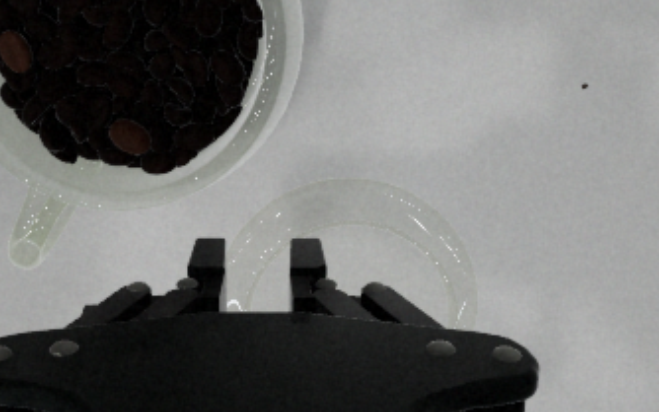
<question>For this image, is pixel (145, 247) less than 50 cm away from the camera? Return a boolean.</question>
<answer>True</answer>
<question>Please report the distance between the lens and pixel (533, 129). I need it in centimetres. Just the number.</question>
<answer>29.0</answer>
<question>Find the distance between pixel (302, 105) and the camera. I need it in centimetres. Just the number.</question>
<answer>28.1</answer>
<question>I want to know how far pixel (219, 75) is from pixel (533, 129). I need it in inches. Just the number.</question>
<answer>4.9</answer>
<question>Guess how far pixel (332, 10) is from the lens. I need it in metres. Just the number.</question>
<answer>0.274</answer>
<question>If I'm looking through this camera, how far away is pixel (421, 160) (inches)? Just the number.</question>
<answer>11.4</answer>
